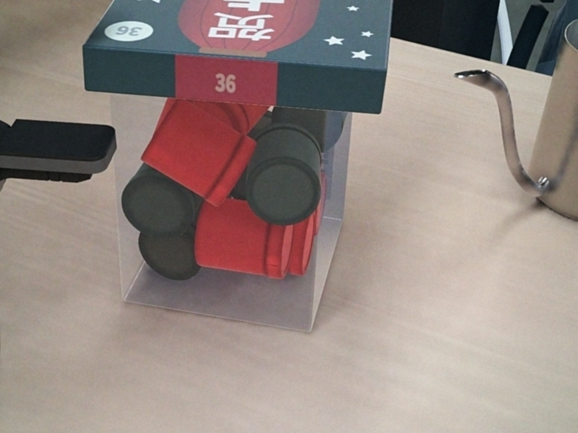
<question>What's the distance to the spot at (8, 97) from the camera position? Say it as you would aloud.</question>
<answer>fifty-seven centimetres</answer>
<question>Does the spot at (460, 63) or the spot at (486, 266) sit farther from the camera?</question>
<answer>the spot at (460, 63)</answer>
<question>The spot at (331, 318) and the spot at (473, 128): distance? Say it as you would aloud.</question>
<answer>eighteen centimetres</answer>
<question>What distance separates the spot at (444, 236) from the camera? Say it as you would aloud.</question>
<answer>forty-eight centimetres</answer>
<question>Say the depth of the spot at (51, 119). Say it as you would aloud.</question>
<answer>fifty-five centimetres</answer>
<question>How much distance separates the camera from the spot at (473, 128)? Say it as you would aloud.</question>
<answer>fifty-six centimetres</answer>
